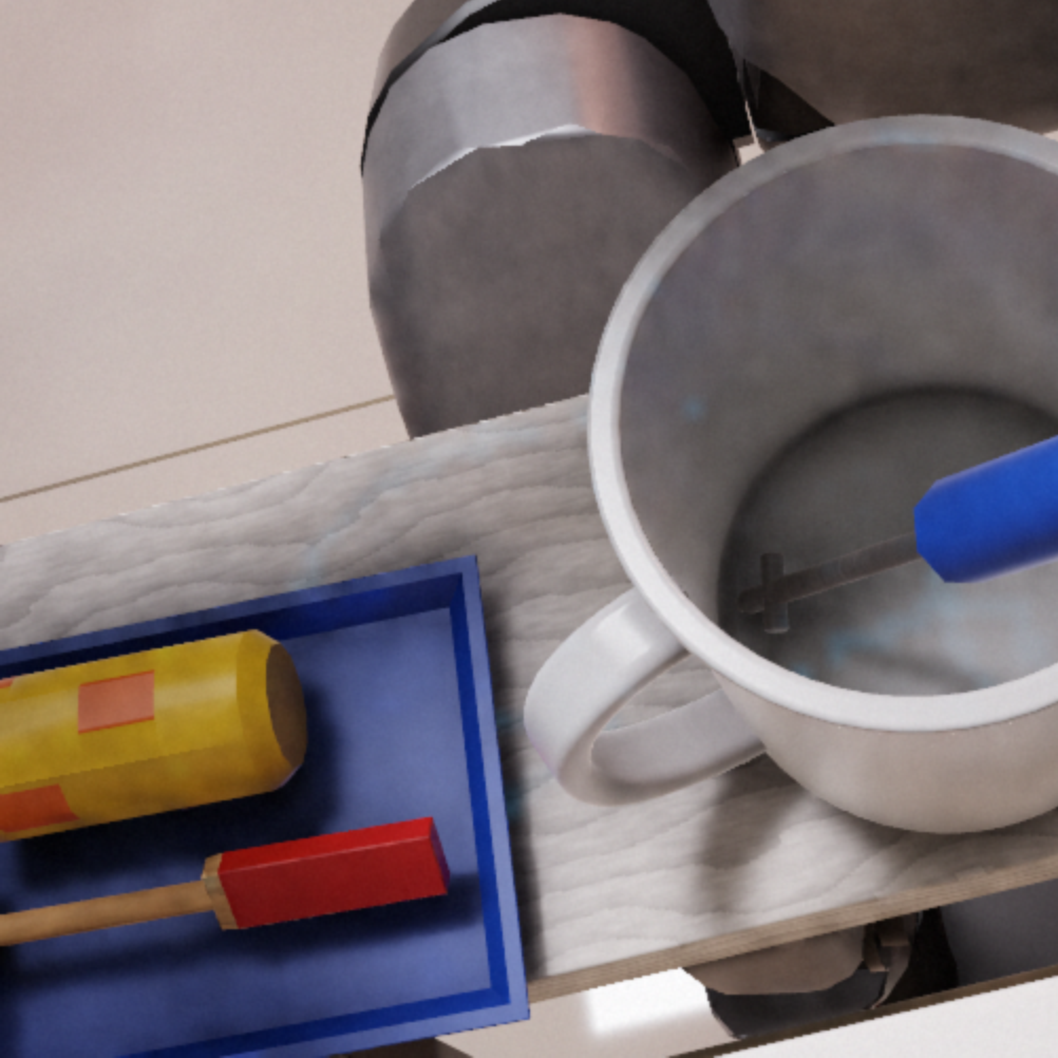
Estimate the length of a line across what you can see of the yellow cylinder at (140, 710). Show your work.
True span ≈ 2.7 cm
Opposite edges: (130, 655), (160, 812)
Span in the image = √((160 − 130)² + (812 − 655)²) = 160 px
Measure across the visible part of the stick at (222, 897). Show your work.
True span ≈ 1.2 cm
Opposite edges: (215, 855), (228, 928)
Span in the image = √((228 − 215)² + (928 − 855)²) = 74 px
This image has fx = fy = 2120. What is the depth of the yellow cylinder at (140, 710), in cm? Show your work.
Distance = focal length × true span / span in the image = 2120 × 2.7 / 160 = 35.8 cm
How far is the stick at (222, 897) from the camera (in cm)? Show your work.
Distance = focal length × true span / span in the image = 2120 × 1.2 / 74 = 34.4 cm
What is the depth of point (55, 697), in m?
0.349
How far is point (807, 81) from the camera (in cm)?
47.1
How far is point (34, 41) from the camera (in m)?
1.400
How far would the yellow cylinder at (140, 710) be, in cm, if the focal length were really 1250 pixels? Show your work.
Distance = focal length × true span / span in the image = 1250 × 2.7 / 160 = 21.1 cm
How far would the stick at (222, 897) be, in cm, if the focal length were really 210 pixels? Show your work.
Distance = focal length × true span / span in the image = 210 × 1.2 / 74 = 3.4 cm
